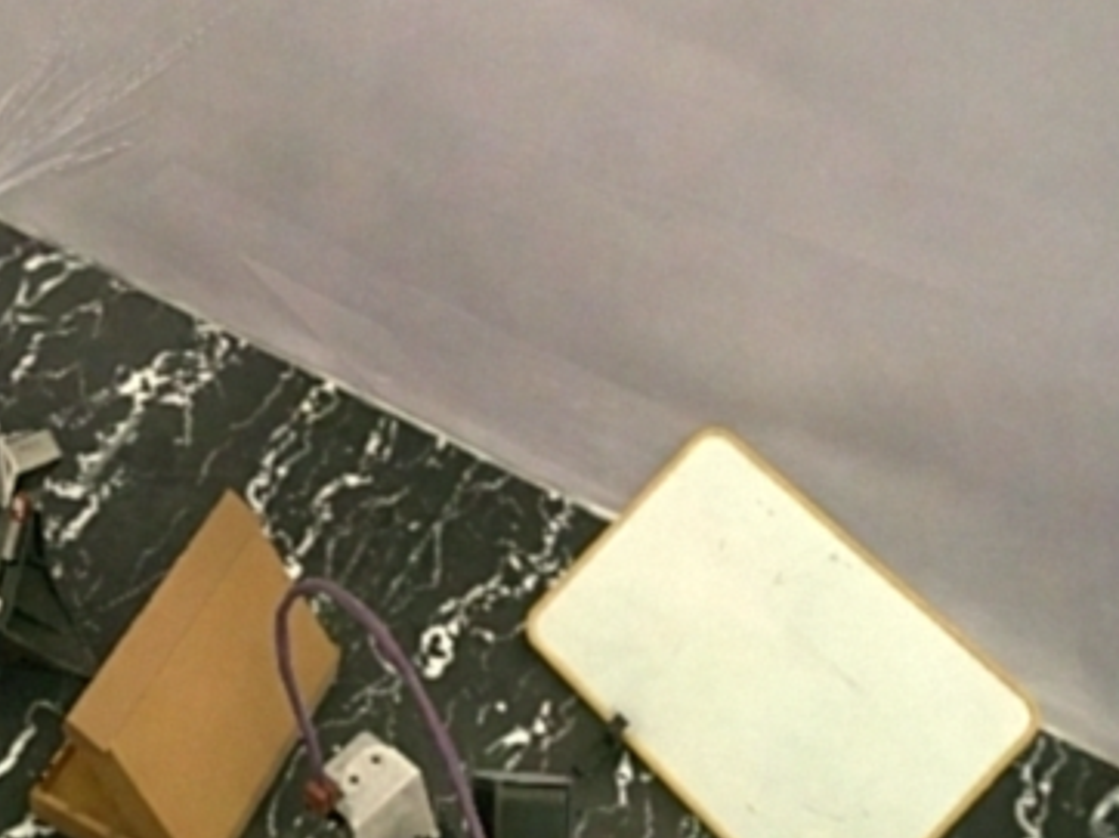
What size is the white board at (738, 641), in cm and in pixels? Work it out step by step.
Actual size ≈ 30.0 cm
Opposite edges: (612, 522), (942, 834)
Size in the image = √((942 − 612)² + (834 − 522)²) = 454 px
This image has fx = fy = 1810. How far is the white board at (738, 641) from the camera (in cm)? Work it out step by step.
Depth = focal length × actual size ÷ size in the image = 1810 × 30.0 ÷ 454 = 119.6 cm
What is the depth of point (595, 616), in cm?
132.6
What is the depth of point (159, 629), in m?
1.179
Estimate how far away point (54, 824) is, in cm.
122.7
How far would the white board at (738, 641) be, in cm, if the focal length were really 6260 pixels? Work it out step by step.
Depth = focal length × actual size ÷ size in the image = 6260 × 30.0 ÷ 454 = 413.7 cm
